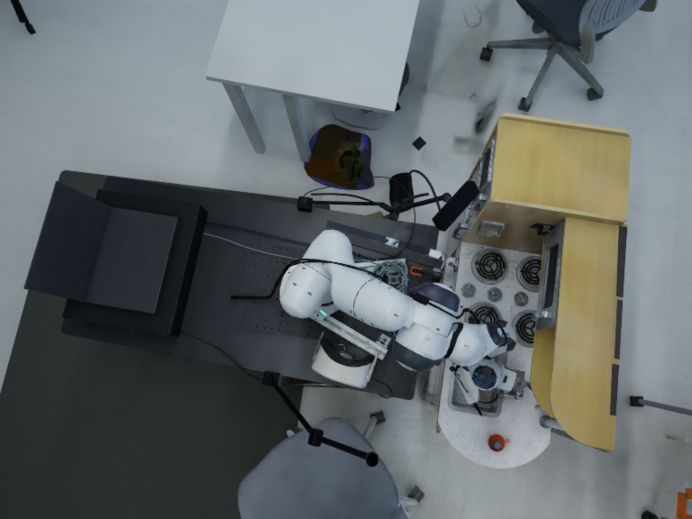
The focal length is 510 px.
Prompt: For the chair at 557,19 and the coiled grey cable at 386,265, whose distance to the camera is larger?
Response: chair

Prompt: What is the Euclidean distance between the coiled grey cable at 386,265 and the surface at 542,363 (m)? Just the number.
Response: 0.57

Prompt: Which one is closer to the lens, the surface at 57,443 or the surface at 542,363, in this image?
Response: surface at 542,363

